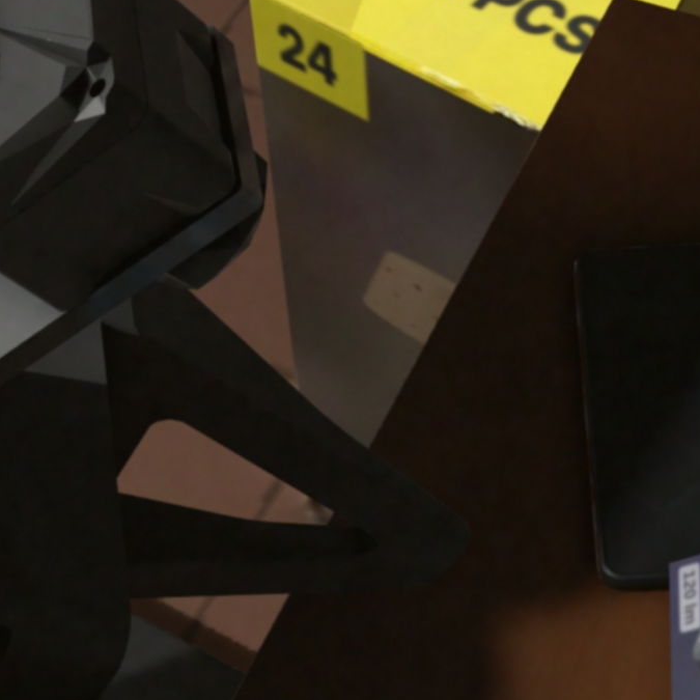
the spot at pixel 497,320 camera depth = 83.9 cm.
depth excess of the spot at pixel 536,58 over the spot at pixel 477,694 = 58.7 cm.
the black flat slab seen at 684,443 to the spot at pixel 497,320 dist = 10.4 cm.
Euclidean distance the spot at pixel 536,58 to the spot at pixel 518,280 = 49.8 cm.
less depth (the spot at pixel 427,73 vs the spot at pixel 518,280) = The spot at pixel 518,280.
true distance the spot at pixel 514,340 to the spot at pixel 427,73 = 51.9 cm.
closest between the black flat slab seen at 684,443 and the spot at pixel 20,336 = The spot at pixel 20,336.
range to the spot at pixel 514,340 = 83.2 cm.
